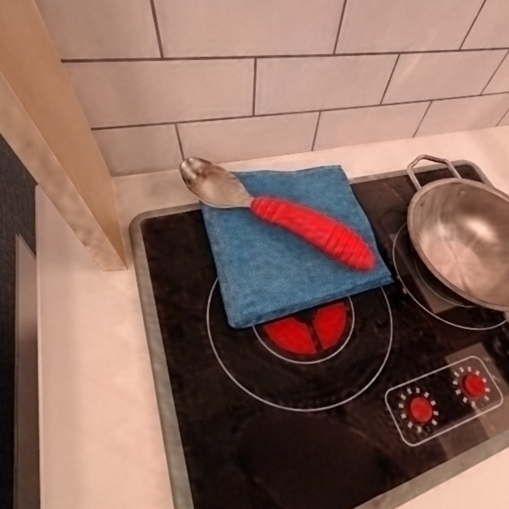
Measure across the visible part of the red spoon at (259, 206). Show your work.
Physical size ≈ 13.2 cm
Edge pixels: (179, 168), (374, 261)
Size in the image = √((374 − 179)² + (261 − 168)²) = 216 px
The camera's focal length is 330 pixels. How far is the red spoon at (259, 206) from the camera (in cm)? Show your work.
Distance = focal length × physical size / size in the image = 330 × 13.2 / 216 = 20.2 cm
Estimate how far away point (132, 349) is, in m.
0.168
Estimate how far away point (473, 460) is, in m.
0.165
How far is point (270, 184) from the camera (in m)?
0.221
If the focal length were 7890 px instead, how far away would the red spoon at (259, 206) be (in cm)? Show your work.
Distance = focal length × physical size / size in the image = 7890 × 13.2 / 216 = 482.2 cm
